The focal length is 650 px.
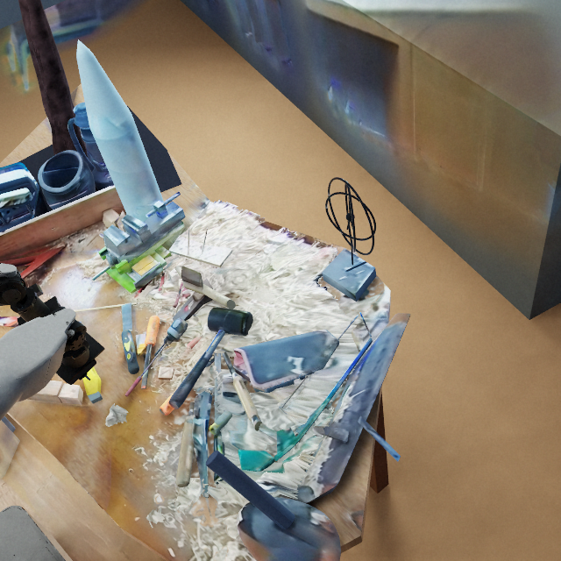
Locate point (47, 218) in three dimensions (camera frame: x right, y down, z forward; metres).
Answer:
(-0.636, -0.169, 1.770)

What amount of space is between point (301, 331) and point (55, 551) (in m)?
0.93

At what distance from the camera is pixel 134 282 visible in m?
1.63

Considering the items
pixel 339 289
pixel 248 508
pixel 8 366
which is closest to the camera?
pixel 8 366

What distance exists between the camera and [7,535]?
70.78 inches

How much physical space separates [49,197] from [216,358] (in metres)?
0.73

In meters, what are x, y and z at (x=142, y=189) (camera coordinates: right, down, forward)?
(-0.367, -0.241, 1.720)

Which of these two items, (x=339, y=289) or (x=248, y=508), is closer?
(x=248, y=508)

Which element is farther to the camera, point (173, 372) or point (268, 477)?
point (173, 372)

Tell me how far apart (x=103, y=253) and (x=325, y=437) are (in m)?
0.79

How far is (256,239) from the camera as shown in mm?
1727

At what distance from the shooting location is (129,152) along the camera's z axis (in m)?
1.64

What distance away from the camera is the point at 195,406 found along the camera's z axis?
1.39 meters

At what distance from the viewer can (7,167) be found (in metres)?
1.90

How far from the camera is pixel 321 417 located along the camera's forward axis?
1.33m

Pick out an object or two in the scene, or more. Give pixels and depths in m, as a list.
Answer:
- blue-grey bench vise [135,246]: 1.663 m
- long blue-grey slab [332,451]: 1.258 m
- pale blue pointed cylinder [118,119]: 1.575 m
- blue-grey tool pouch [270,360]: 1.404 m
- dark navy stand [266,527]: 1.172 m

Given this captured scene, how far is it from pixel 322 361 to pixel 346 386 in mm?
74

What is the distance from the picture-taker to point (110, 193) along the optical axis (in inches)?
71.34
